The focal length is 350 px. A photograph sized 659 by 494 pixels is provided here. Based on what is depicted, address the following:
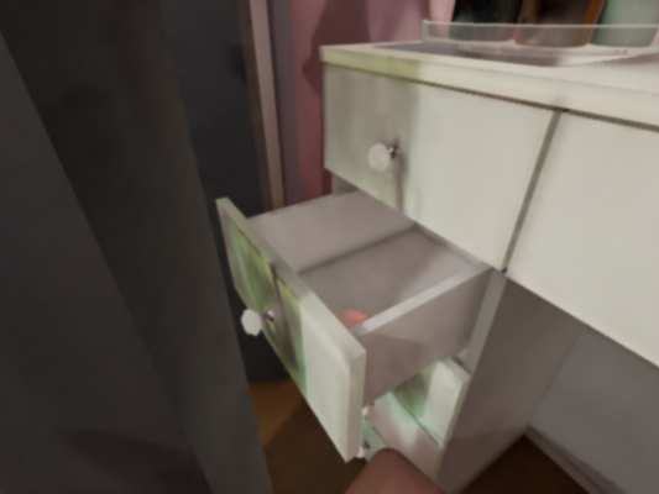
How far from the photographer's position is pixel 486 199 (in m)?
0.276

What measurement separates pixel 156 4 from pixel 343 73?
8.36 inches

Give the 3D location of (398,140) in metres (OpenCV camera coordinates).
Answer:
(0.068, -0.104, 0.339)

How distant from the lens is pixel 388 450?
0.354 m

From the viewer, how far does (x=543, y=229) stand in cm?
24.4

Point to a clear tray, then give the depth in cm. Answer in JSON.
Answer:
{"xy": [599, 38], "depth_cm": 24.3}

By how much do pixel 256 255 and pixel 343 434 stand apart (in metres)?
0.173

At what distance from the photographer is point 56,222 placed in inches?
5.36

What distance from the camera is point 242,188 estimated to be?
0.603 meters

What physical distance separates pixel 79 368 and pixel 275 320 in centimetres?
18.7

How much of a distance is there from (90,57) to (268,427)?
32.44 inches

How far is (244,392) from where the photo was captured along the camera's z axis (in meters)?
0.401

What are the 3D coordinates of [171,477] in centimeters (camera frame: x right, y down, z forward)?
(-11.4, 16.6, 25.4)

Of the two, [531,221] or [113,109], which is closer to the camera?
[113,109]

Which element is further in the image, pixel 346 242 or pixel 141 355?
pixel 346 242

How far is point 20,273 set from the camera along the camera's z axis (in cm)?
14.8

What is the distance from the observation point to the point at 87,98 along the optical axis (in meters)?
0.140

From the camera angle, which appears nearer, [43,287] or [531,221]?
[43,287]
